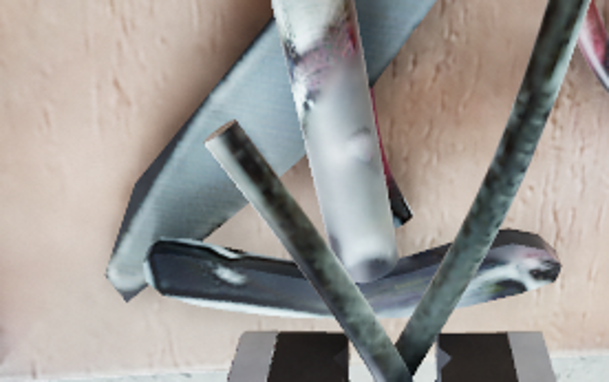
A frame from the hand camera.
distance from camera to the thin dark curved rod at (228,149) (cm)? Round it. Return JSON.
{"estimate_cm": 9}
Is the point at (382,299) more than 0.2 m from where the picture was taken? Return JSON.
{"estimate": true}
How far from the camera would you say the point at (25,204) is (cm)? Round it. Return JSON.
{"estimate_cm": 27}
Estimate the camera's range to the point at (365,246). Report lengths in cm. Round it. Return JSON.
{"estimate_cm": 24}
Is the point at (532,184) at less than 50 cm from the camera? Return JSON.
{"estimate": true}
